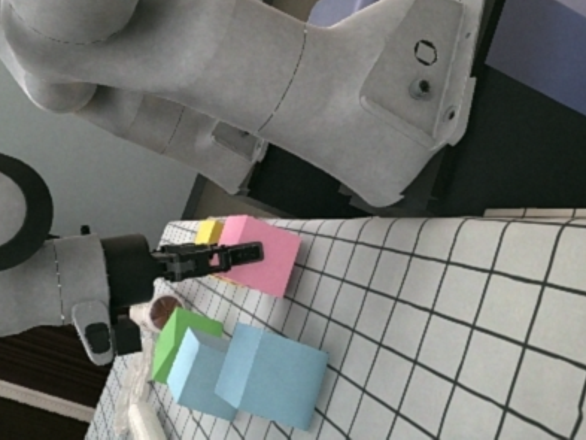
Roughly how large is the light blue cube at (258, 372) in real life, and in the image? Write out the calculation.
Physical size ≈ 9.2 cm
Edge pixels: (225, 361), (318, 392)
Apparent size = √((318 − 225)² + (392 − 361)²) = 98 px
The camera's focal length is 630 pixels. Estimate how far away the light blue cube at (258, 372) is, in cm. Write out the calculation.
Distance from the camera = focal length × physical size / apparent size = 630 × 9.2 / 98 = 59.1 cm
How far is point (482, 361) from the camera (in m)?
0.400
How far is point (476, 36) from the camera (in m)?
0.540
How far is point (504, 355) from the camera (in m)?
0.385
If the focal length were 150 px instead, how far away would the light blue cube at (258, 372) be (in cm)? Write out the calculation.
Distance from the camera = focal length × physical size / apparent size = 150 × 9.2 / 98 = 14.1 cm
